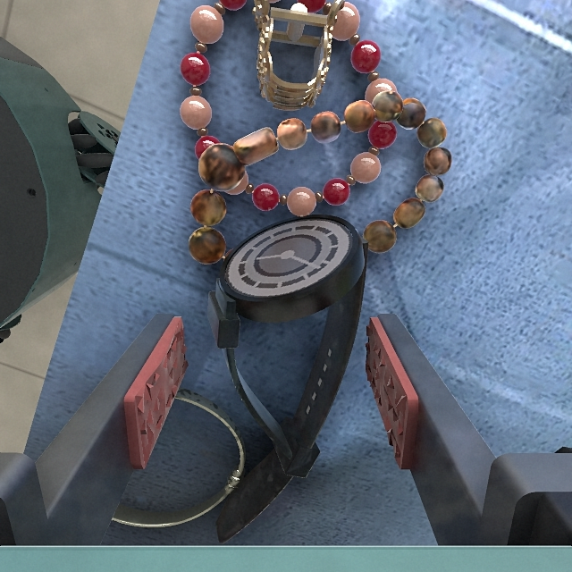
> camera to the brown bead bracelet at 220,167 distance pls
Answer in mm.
107 millimetres
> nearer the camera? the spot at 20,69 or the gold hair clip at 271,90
the gold hair clip at 271,90
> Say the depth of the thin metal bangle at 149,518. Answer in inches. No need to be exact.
6 inches
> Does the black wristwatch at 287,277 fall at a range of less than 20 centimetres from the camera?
yes
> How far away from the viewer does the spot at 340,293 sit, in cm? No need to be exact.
10 centimetres
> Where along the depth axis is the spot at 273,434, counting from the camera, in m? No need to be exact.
0.13 metres
